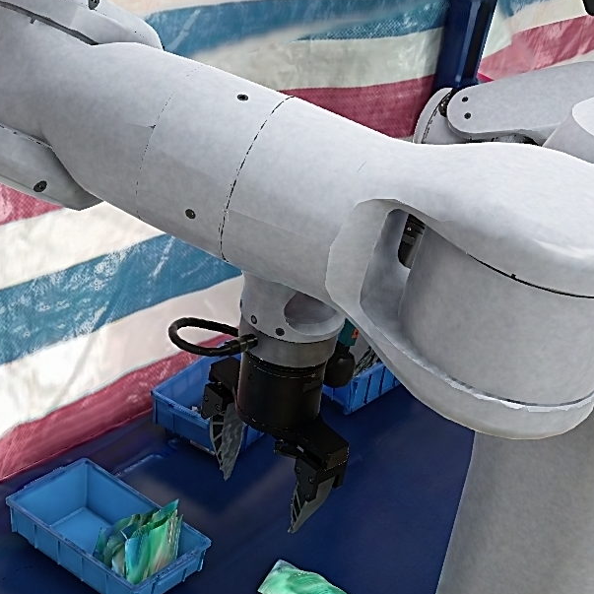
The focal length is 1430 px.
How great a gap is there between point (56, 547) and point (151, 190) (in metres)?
0.534

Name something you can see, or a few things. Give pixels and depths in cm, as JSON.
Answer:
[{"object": "blue bin", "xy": [62, 502], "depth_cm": 124.4}]

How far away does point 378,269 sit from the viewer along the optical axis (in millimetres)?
745

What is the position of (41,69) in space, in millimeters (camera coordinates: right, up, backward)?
(-132, 117, -742)

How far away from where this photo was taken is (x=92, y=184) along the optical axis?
29.59 inches

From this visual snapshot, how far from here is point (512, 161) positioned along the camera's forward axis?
699 mm

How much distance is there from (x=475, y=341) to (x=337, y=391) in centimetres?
80.6

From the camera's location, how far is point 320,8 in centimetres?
143.9

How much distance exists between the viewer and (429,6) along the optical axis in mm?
1551

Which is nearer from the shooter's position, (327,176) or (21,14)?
(327,176)

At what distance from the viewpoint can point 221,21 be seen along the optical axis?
1358mm

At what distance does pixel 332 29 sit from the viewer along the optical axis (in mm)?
1462

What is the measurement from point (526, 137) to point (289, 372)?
13.91 inches

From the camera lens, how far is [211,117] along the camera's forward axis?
2.354 ft

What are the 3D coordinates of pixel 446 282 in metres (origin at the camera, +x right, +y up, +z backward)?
(0.072, 0.007, -0.684)

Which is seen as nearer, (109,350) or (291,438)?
(291,438)

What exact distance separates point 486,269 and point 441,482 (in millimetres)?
781
